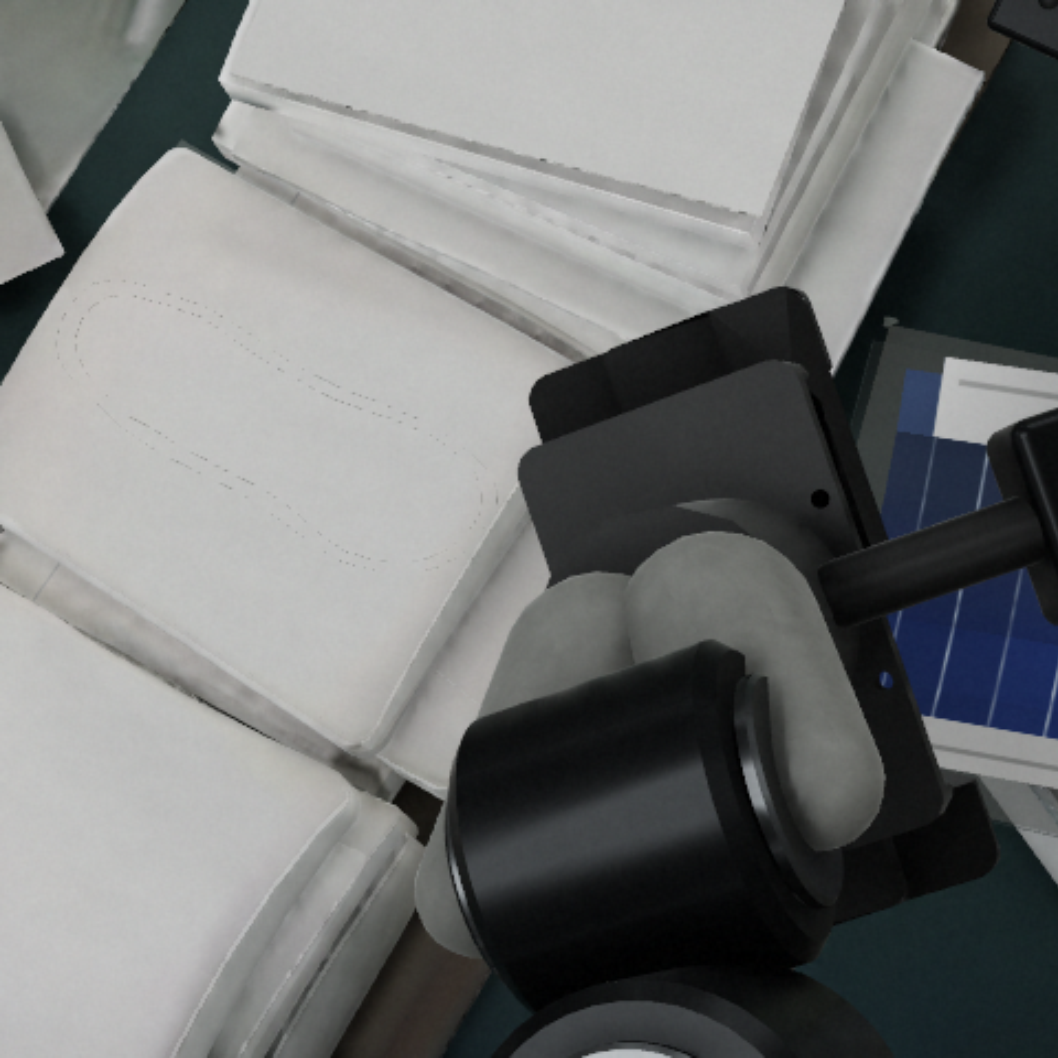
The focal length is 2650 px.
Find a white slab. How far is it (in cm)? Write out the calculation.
Pixel: (384, 353)
Endpoints: (159, 614), (389, 257)
Apparent span = √((389 - 159)² + (614 - 257)²) = 425 px
Real span ≈ 17.9 cm
Distance = focal length × real span / apparent span = 2650 × 17.9 / 425 = 111.6 cm
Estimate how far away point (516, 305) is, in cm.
113.4
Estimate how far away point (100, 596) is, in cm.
113.0
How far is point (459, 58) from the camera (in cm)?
109.0
